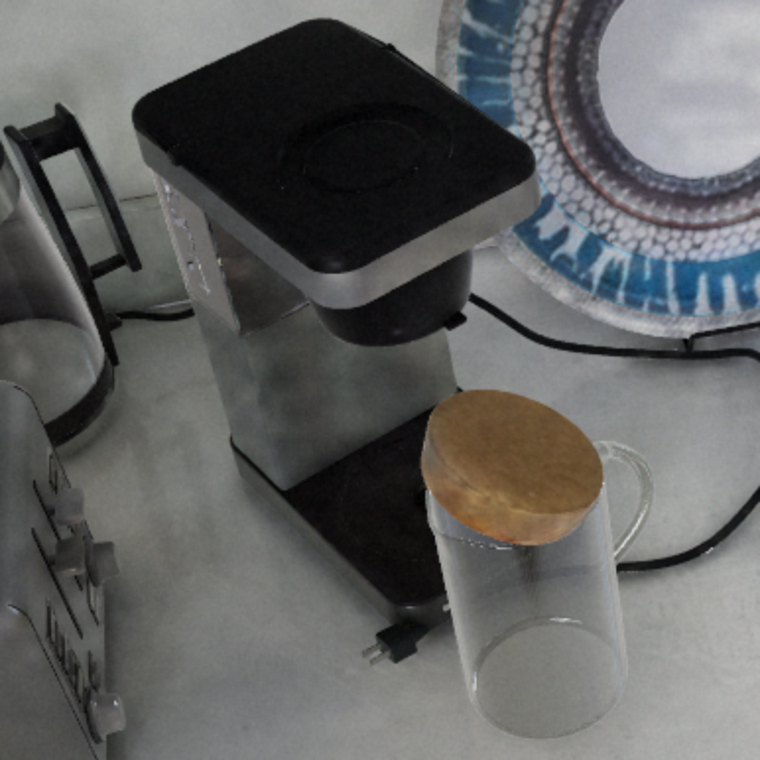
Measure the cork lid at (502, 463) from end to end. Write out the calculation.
Actual size ~ 11.1 cm
Edge pixels: (427, 426), (590, 507)
Size in the image = sqrt((590 - 427)**2 + (507 - 426)**2) = 182 px
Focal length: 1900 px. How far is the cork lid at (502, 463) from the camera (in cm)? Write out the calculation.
Depth = focal length * actual size / size in the image = 1900 * 11.1 / 182 = 115.9 cm
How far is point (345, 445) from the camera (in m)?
1.455
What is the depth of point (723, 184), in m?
1.565
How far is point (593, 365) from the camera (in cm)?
157.5
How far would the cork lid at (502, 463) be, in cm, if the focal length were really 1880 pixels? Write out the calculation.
Depth = focal length * actual size / size in the image = 1880 * 11.1 / 182 = 114.7 cm
